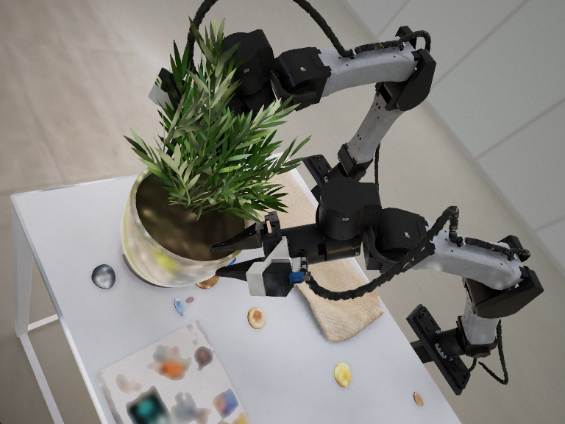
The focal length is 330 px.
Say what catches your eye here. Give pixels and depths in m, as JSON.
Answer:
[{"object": "small dark grey disc", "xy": [107, 278], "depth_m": 0.499}, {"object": "green plant", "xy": [191, 219], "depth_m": 0.475}, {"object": "yellow oval disc", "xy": [343, 374], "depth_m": 0.641}]

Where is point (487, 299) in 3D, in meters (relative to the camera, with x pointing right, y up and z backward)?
(0.337, -0.143, -0.537)

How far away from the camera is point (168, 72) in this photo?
41.8 centimetres

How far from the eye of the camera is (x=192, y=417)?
46.6 centimetres

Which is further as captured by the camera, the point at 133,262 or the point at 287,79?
the point at 287,79

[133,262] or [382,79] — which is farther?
[382,79]

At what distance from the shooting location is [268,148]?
479 mm

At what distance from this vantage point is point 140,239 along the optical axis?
16.45 inches

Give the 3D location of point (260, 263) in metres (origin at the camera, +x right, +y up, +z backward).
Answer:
(-0.025, -0.059, -0.379)

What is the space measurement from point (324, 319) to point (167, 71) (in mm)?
521

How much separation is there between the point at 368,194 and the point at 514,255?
0.896 ft

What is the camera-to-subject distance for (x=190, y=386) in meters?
0.485

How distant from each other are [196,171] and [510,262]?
476mm

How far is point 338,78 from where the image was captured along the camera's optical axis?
52.1 centimetres

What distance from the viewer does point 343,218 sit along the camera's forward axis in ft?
1.254

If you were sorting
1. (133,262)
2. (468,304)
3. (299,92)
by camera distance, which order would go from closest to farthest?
(133,262)
(299,92)
(468,304)

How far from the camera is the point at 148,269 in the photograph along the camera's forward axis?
0.452 m

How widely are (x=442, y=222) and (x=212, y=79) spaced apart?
28.9 cm
